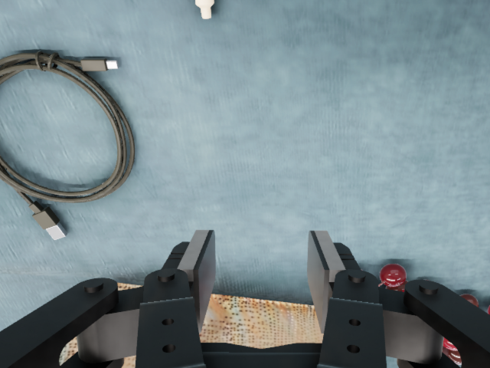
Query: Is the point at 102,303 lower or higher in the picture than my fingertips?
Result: lower
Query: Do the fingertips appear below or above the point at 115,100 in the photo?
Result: below
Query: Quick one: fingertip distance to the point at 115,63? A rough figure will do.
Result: 7 in
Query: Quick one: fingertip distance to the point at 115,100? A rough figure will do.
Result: 7 in
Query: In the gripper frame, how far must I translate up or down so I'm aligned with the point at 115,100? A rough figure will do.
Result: up: 2 in
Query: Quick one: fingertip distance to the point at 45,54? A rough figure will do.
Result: 8 in
